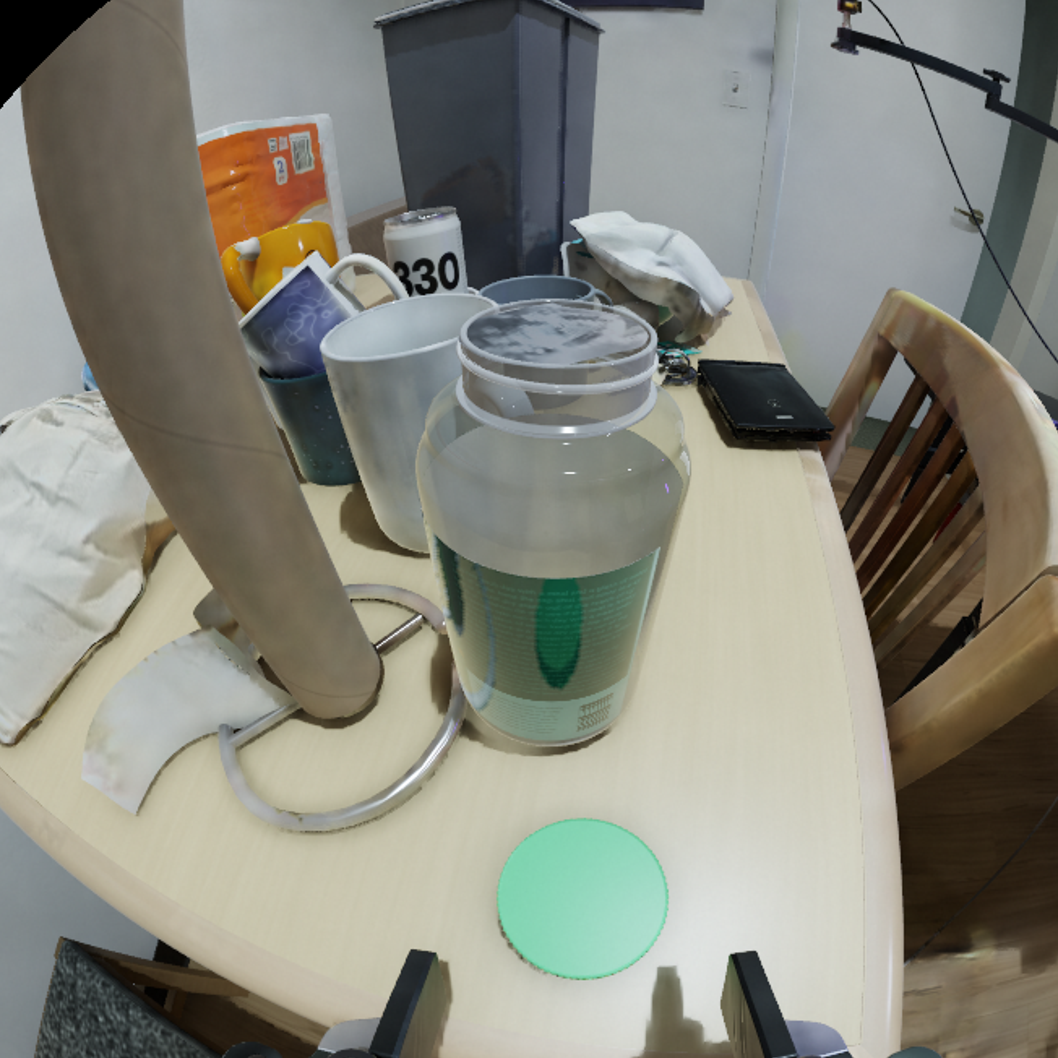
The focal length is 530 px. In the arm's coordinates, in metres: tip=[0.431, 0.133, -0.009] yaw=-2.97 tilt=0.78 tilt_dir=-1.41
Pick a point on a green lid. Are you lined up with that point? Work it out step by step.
Green lid: at (576, 898)
Where the gripper would land if lowered vertically: (584, 965)
Gap right in the picture ≈ -0.003 m
Gap up in the picture ≈ 0.024 m
Picture right, in the arm's axes = (cos(yaw), sin(yaw)) = (cos(-2.97), sin(-2.97)) = (-0.985, -0.171)
Picture up, in the arm's axes = (-sin(yaw), cos(yaw)) = (0.171, -0.985)
Move = gap right × picture right + gap up × picture up = -0.003 × (-0.985, -0.171) + 0.024 × (0.171, -0.985) = (0.007, -0.023) m
New position = tip + move = (0.431, 0.133) + (0.007, -0.023) = (0.438, 0.110) m
Distance to move = √(0.007² + (-0.023)²) = 0.024 m
Lined up (within 0.02 m)? 0.024 ≥ 0.02, so no
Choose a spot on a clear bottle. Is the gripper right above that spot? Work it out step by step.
Clear bottle: at (565, 536)
Where the gripper would land if lowered vertically: (584, 965)
Gap right in the picture ≈ -0.005 m
Gap up in the picture ≈ 0.086 m
Picture right, in the arm's axes = (cos(yaw), sin(yaw)) = (cos(-2.97), sin(-2.97)) = (-0.985, -0.171)
Picture up, in the arm's axes = (-sin(yaw), cos(yaw)) = (0.171, -0.985)
Move = gap right × picture right + gap up × picture up = -0.005 × (-0.985, -0.171) + 0.086 × (0.171, -0.985) = (0.020, -0.084) m
New position = tip + move = (0.431, 0.133) + (0.020, -0.084) = (0.451, 0.049) m
Distance to move = √(0.020² + (-0.084)²) = 0.086 m
Lined up (within 0.02 m)? 0.086 ≥ 0.02, so no
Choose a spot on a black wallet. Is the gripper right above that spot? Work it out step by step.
Black wallet: at (761, 412)
Where the gripper would land if lowered vertically: (584, 965)
Gap right in the picture ≈ 0.125 m
Gap up in the picture ≈ 0.327 m
Picture right, in the arm's axes = (cos(yaw), sin(yaw)) = (cos(-2.97), sin(-2.97)) = (-0.985, -0.171)
Picture up, in the arm's axes = (-sin(yaw), cos(yaw)) = (0.171, -0.985)
Move = gap right × picture right + gap up × picture up = 0.125 × (-0.985, -0.171) + 0.327 × (0.171, -0.985) = (-0.067, -0.343) m
New position = tip + move = (0.431, 0.133) + (-0.067, -0.343) = (0.364, -0.210) m
Distance to move = √((-0.067)² + (-0.343)²) = 0.349 m
Lined up (within 0.02 m)? 0.349 ≥ 0.02, so no
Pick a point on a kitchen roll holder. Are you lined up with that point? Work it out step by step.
Kitchen roll holder: at (408, 787)
Where the gripper would land if lowered vertically: (584, 965)
Gap right in the picture ≈ -0.071 m
Gap up in the picture ≈ 0.065 m
Picture right, in the arm's axes = (cos(yaw), sin(yaw)) = (cos(-2.97), sin(-2.97)) = (-0.985, -0.171)
Picture up, in the arm's axes = (-sin(yaw), cos(yaw)) = (0.171, -0.985)
Move = gap right × picture right + gap up × picture up = -0.071 × (-0.985, -0.171) + 0.065 × (0.171, -0.985) = (0.081, -0.052) m
New position = tip + move = (0.431, 0.133) + (0.081, -0.052) = (0.512, 0.081) m
Distance to move = √(0.081² + (-0.052)²) = 0.096 m
Lined up (within 0.02 m)? 0.096 ≥ 0.02, so no
